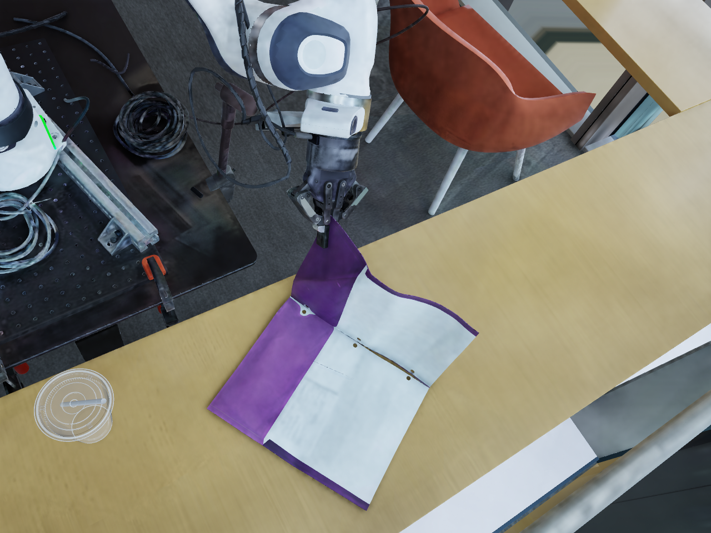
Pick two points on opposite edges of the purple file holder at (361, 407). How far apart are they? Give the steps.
True size ~ 29.4 cm
Edge pixels: (273, 316), (418, 408)
Size in pixels = sqrt((418 - 273)**2 + (408 - 316)**2) = 172 px
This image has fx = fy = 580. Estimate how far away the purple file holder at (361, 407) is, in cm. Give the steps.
Distance = focal length * true size / size in pixels = 580 * 29.4 / 172 = 99.1 cm
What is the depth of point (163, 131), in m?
1.125
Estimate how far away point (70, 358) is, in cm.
162.1
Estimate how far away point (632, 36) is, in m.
1.601
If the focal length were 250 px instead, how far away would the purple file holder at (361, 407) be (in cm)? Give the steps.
Distance = focal length * true size / size in pixels = 250 * 29.4 / 172 = 42.7 cm
